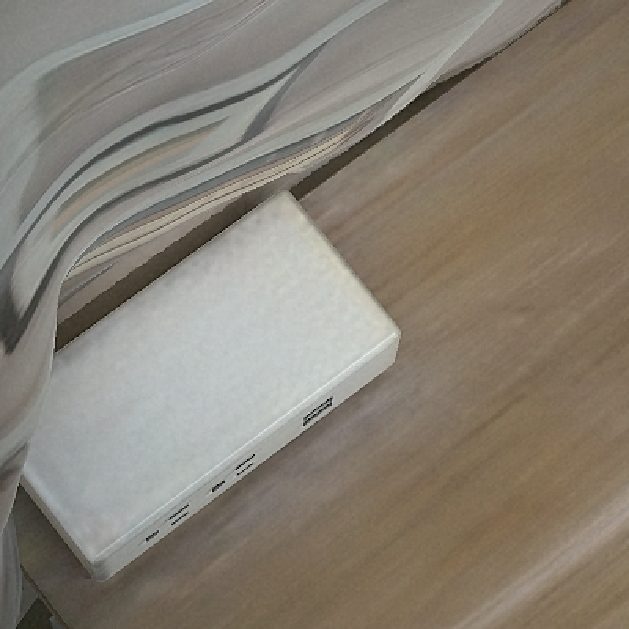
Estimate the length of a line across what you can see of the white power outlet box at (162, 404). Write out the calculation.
True size ≈ 14.1 cm
Endpoints: (34, 501), (349, 264)
Size in pixels = √((349 − 34)² + (501 − 264)²) = 394 px
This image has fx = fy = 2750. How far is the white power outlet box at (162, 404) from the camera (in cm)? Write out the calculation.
Distance from the camera = focal length × true size ÷ size in pixels = 2750 × 14.1 ÷ 394 = 98.4 cm
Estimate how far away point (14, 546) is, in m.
1.00
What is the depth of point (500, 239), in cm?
106.1
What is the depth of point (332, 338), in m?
0.99
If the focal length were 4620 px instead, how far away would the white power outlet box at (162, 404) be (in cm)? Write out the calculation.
Distance from the camera = focal length × true size ÷ size in pixels = 4620 × 14.1 ÷ 394 = 165.3 cm
